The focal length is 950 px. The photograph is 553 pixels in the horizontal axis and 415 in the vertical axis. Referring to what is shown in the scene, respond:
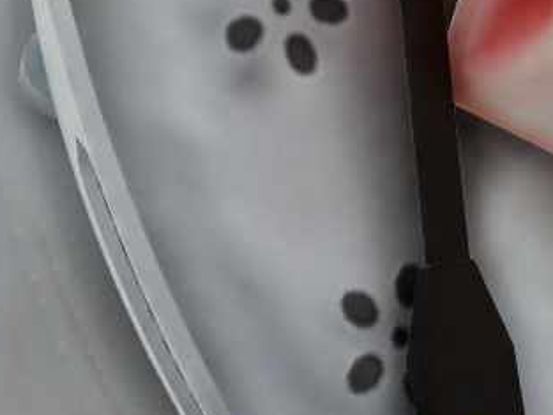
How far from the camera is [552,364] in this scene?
0.173 m

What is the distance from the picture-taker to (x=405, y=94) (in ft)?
0.566

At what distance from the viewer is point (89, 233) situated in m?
0.168

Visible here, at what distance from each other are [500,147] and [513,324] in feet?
0.109

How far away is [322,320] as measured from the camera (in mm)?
160

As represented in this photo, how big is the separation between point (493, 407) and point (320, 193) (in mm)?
47

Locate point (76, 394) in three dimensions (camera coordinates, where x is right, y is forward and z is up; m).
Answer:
(-0.033, 0.163, -0.031)

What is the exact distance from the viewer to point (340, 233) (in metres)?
0.164

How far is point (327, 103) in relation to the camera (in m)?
0.167

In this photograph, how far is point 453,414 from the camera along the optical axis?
0.158m

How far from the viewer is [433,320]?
6.21 inches

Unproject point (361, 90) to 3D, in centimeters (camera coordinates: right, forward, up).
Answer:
(1.5, 17.0, 2.1)
